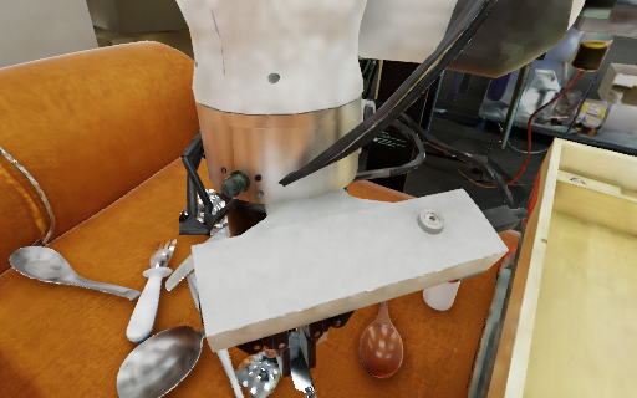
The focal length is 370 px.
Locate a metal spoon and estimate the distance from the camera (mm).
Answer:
(61,270), 425 mm

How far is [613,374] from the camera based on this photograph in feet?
0.758

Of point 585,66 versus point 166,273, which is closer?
point 166,273

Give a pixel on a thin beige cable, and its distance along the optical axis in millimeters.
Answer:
(10, 159), 430 millimeters

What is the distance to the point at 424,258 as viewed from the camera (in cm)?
15.5

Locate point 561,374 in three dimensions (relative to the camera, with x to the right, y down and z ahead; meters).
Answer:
(0.153, 0.111, 0.230)

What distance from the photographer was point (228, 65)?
6.06 inches

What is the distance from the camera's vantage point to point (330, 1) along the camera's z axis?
5.64 inches

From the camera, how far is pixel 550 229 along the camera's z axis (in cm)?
33.6

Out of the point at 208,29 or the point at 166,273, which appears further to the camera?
the point at 166,273

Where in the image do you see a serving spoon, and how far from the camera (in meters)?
(182, 347), 0.351 meters

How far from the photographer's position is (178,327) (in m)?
0.357

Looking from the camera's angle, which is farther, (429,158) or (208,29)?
(429,158)

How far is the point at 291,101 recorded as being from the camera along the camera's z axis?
0.511 ft

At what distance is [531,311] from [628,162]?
0.842 feet

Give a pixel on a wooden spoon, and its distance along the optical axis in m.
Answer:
(371, 347), 0.362 m

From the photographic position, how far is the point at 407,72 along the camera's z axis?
1.936ft

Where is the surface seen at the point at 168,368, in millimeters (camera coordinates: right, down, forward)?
(-140, 158, 341)

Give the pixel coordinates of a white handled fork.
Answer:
(159,268)

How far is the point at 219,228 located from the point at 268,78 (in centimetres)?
36.4

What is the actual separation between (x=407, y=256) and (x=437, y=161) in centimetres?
151.9

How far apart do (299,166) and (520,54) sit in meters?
0.126
